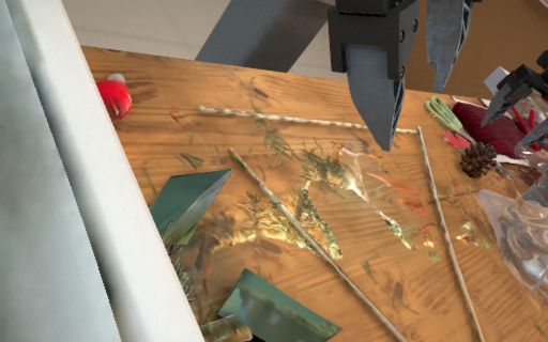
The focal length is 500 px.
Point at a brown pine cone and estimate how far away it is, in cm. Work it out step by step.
Position in the image: (474, 168)
Opposite edges: (465, 172), (492, 146)
Apparent size = sqrt((492 - 465)^2 + (172 - 146)^2) = 37 px
Physical size: about 6.1 cm
Depth = focal length * physical size / apparent size = 500 * 6.1 / 37 = 82.4 cm
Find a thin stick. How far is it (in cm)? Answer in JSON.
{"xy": [314, 244], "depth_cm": 46.2}
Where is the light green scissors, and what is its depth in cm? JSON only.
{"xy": [450, 120], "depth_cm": 91.2}
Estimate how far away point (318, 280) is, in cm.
44.1
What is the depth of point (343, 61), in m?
0.247
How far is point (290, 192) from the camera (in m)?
0.502
